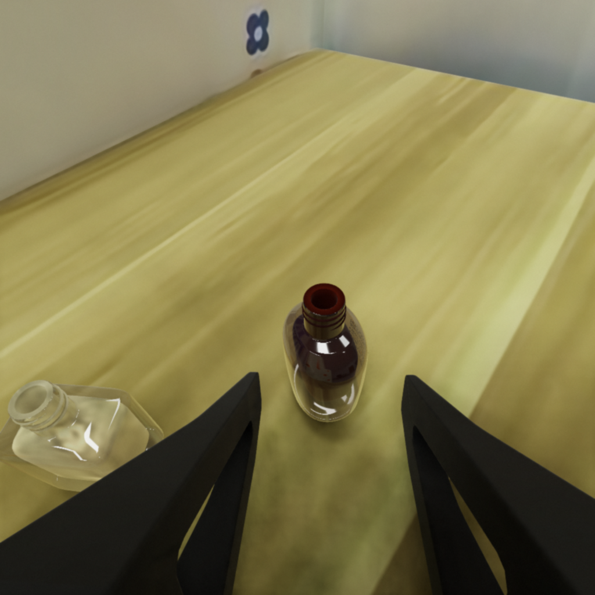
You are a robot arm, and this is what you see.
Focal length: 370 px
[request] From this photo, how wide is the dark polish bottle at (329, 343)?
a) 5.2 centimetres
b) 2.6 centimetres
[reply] b
